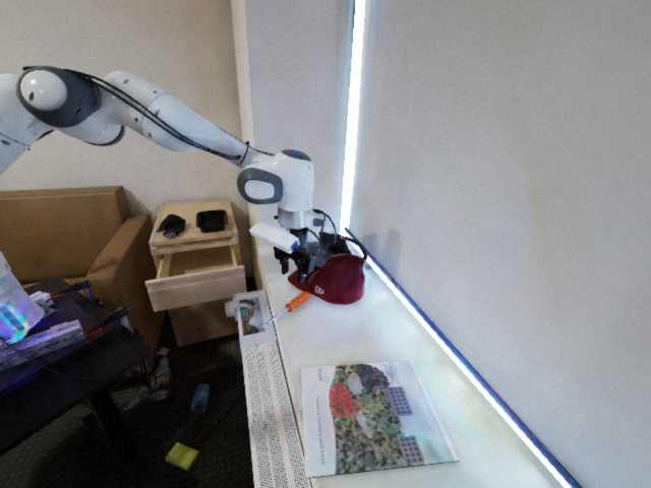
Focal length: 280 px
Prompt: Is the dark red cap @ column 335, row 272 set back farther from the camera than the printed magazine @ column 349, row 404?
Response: yep

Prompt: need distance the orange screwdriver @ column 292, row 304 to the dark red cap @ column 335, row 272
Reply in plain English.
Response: Estimated: 17 centimeters.

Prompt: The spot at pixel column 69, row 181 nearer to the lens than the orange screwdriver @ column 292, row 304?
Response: nope

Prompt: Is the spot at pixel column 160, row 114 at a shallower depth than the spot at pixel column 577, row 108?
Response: nope

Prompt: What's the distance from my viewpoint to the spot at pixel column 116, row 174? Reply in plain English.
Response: Close to 159 centimeters.

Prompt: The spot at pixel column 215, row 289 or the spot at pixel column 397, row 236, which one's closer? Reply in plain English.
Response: The nearer one is the spot at pixel column 397, row 236.

